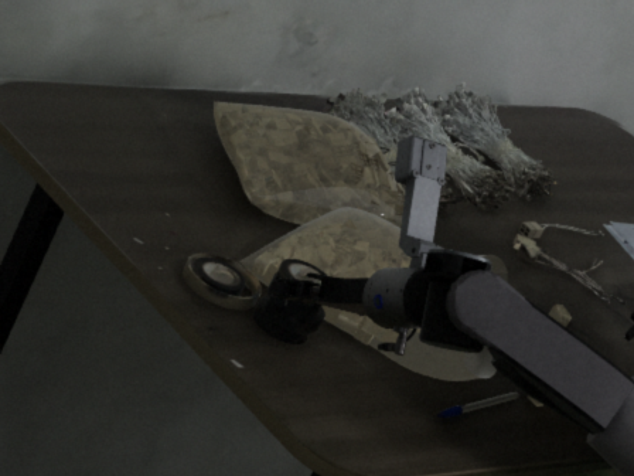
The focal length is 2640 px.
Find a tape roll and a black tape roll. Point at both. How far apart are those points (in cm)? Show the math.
Tape roll: pixel (256, 292), depth ≈ 284.4 cm
Black tape roll: pixel (208, 269), depth ≈ 283.6 cm
Offset in the image plane ≈ 5.6 cm
Depth offset = 284.4 - 283.6 = 0.8 cm
Straight-line distance = sqrt(offset in the image plane^2 + depth offset^2) = sqrt(5.6^2 + 0.8^2) = 5.7 cm
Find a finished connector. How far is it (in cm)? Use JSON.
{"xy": [529, 248], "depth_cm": 326.4}
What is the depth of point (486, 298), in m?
2.344
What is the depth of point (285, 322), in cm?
278.0
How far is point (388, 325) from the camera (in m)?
2.466
